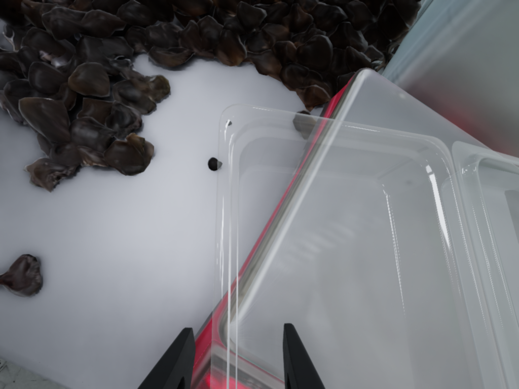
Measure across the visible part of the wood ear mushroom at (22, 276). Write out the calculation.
Physical span ≈ 2.7 cm
Edge pixels: (11, 264), (36, 291)
Span in pixels = √((36 − 11)² + (291 − 264)²) = 37 px
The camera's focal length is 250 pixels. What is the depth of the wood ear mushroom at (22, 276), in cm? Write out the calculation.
Depth = focal length × physical span / span in pixels = 250 × 2.7 / 37 = 18.2 cm
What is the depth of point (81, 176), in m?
0.226
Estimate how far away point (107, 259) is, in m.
0.215
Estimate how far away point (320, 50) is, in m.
0.294
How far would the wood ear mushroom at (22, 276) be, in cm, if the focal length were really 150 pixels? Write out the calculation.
Depth = focal length × physical span / span in pixels = 150 × 2.7 / 37 = 10.9 cm
